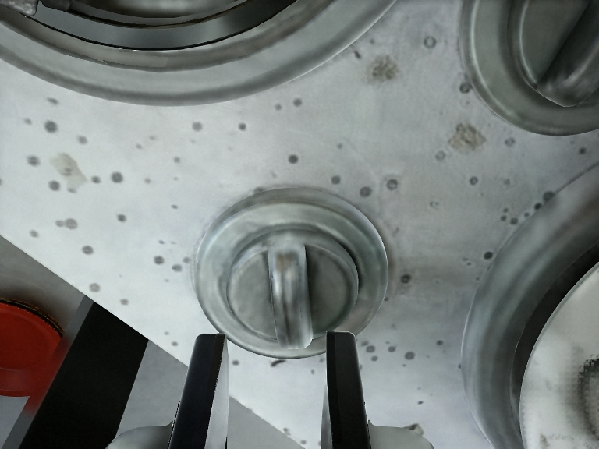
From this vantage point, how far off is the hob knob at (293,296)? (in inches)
Somewhere near 6 inches.

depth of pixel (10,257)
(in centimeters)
Around 83 centimeters.

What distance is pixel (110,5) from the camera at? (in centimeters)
Estimated at 14 centimeters.

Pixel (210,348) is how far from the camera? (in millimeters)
134 millimeters from the camera.

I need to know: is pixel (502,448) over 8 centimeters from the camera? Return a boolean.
true

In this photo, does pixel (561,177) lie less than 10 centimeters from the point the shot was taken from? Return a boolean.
false

